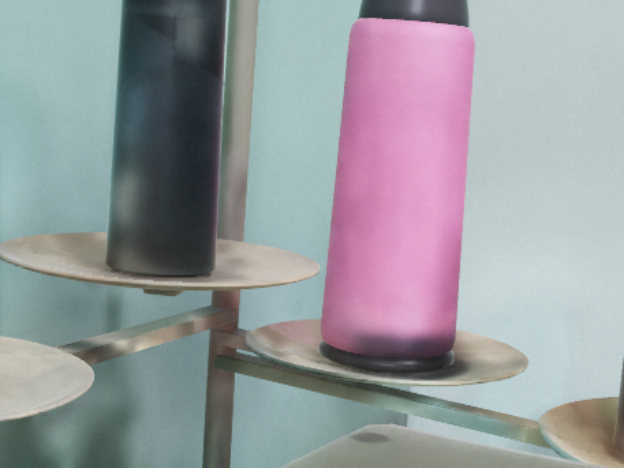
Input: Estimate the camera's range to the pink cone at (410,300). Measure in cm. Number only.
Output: 53.3
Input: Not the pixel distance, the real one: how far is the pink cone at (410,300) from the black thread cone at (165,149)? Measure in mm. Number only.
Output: 124
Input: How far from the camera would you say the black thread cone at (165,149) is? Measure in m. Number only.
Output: 0.483
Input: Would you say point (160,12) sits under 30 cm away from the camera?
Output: nope
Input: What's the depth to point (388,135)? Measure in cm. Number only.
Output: 52.6
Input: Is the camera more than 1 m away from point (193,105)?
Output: nope
